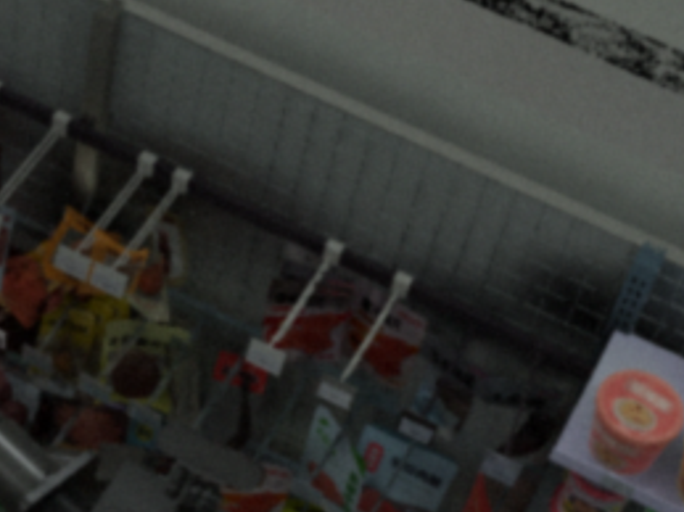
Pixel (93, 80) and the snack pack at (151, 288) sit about 0.36 m from each other.
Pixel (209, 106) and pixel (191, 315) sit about 0.44 m from each other.
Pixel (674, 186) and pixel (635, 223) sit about 0.12 m from each other.
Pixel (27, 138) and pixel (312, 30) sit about 0.60 m from each other.
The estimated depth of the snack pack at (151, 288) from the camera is 3.63 m.
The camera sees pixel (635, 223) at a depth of 3.53 m.
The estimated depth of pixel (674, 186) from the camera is 3.44 m.
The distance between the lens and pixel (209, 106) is 3.56 m.
